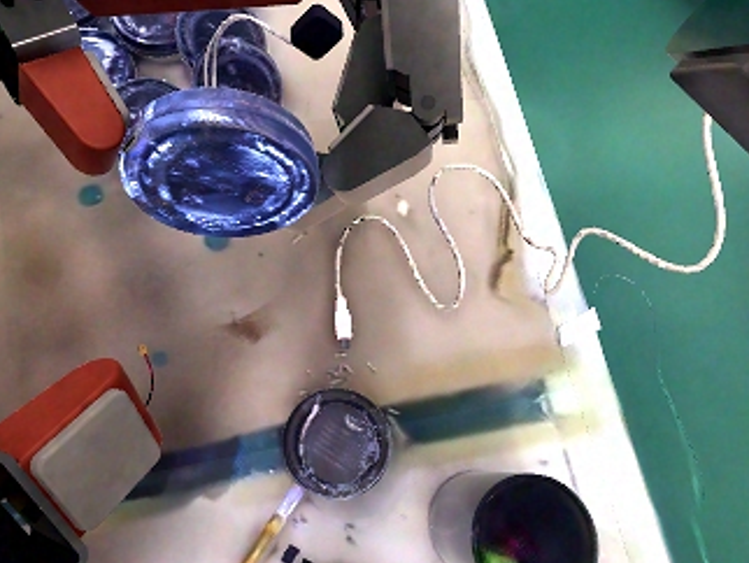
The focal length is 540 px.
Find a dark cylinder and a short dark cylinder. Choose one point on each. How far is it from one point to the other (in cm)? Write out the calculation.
Dark cylinder: at (524, 557), depth ≈ 26.5 cm
Short dark cylinder: at (350, 445), depth ≈ 31.2 cm
Difference across the image ≈ 9.4 cm
Depth difference = 31.2 − 26.5 = 4.7 cm
Straight-line distance = √(difference across the image² + depth difference²) = √(9.4² + 4.7²) = 10.5 cm
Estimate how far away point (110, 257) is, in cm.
36.4
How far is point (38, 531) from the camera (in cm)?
12.4
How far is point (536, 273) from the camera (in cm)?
38.4
